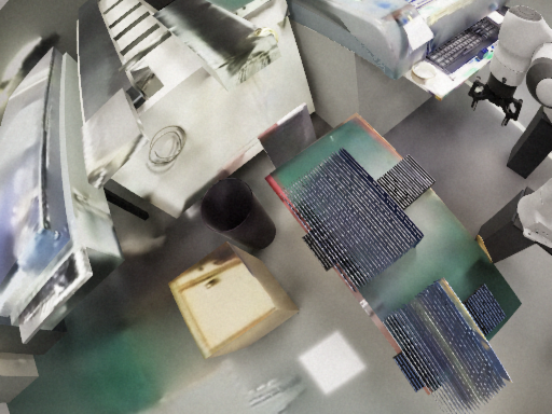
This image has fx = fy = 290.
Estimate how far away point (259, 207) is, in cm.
116.4
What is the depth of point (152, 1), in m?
1.019
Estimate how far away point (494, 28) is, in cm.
72.7
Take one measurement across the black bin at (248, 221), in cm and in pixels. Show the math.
Physical size ≈ 21.9 cm
Opposite edges: (215, 232), (259, 202)
Size in pixels = √((259 - 215)² + (232 - 202)²) = 53 px
